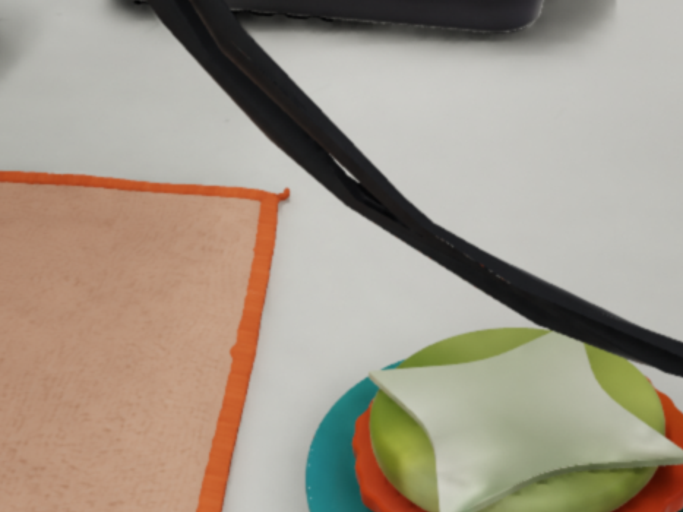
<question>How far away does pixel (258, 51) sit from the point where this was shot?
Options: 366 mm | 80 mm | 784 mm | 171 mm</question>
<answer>171 mm</answer>
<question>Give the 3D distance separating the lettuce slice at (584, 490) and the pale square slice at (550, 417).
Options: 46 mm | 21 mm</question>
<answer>21 mm</answer>
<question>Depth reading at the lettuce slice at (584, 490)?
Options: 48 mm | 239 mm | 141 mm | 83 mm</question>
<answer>239 mm</answer>
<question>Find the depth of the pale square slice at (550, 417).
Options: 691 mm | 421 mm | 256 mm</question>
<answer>256 mm</answer>
